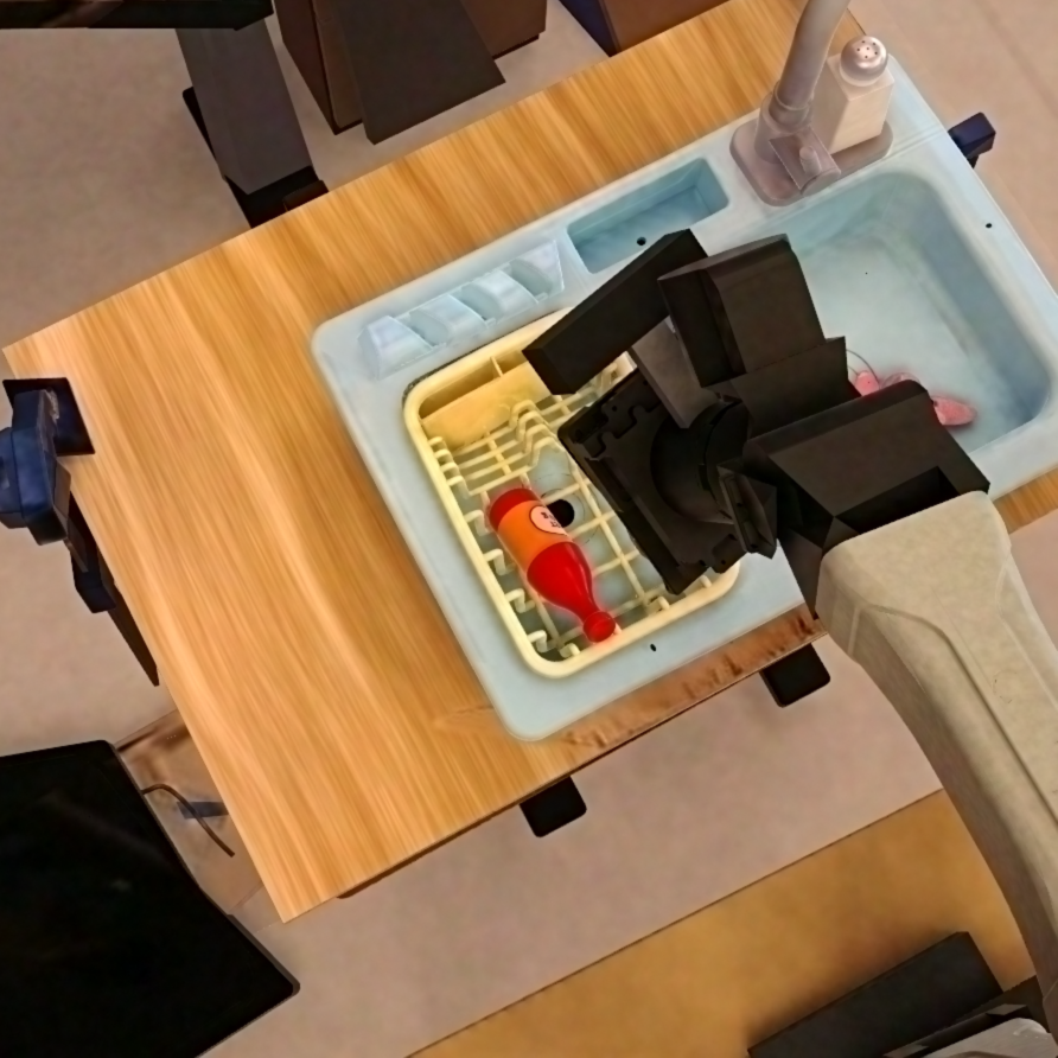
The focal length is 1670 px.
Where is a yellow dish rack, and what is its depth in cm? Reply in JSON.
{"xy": [467, 394], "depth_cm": 93.8}
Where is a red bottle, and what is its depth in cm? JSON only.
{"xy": [568, 571], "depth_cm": 90.5}
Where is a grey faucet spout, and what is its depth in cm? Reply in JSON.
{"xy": [785, 93], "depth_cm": 90.4}
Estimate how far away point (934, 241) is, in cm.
100.0
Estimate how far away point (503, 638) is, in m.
0.905
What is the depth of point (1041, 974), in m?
0.543
